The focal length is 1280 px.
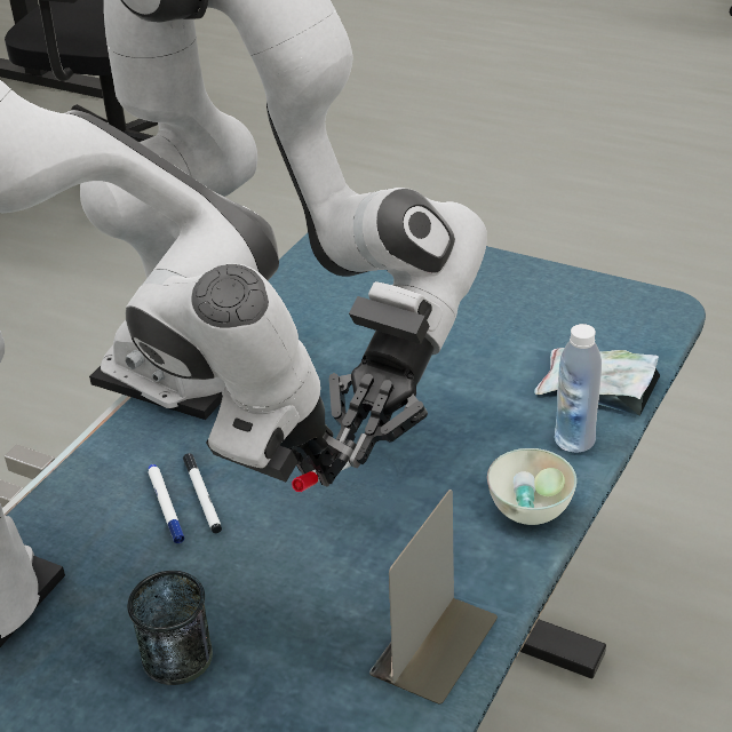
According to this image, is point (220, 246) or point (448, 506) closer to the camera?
point (220, 246)

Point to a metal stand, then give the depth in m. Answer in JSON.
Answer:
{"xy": [418, 645], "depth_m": 1.487}

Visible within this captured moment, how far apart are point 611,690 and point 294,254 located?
0.983 metres

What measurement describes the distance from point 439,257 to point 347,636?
0.462 meters

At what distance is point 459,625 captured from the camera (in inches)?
59.69

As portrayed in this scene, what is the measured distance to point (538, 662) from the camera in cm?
239.5

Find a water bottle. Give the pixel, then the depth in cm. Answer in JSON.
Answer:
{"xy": [583, 363], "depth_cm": 165.6}

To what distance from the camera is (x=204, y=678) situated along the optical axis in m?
1.473

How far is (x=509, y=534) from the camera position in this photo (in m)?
1.633

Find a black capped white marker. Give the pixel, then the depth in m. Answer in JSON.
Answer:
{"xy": [215, 520], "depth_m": 1.656}

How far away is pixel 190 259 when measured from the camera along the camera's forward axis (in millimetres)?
1246

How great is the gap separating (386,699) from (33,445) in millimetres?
1716

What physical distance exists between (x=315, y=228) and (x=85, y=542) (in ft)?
1.656

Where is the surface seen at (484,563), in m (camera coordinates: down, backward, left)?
(0.246, -1.596, -0.148)

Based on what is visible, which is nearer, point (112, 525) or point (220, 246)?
point (220, 246)

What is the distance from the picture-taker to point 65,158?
3.893 feet

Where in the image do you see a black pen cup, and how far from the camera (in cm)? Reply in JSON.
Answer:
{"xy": [188, 657], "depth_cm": 149.4}

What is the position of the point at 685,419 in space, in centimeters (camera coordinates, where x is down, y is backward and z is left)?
(12.2, -292.5, -73.2)

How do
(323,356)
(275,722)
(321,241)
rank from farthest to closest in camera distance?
(323,356) > (321,241) > (275,722)

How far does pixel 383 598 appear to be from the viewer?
155.7 centimetres

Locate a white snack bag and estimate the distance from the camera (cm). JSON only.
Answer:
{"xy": [638, 372], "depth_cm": 181.7}

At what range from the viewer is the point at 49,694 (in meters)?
1.464
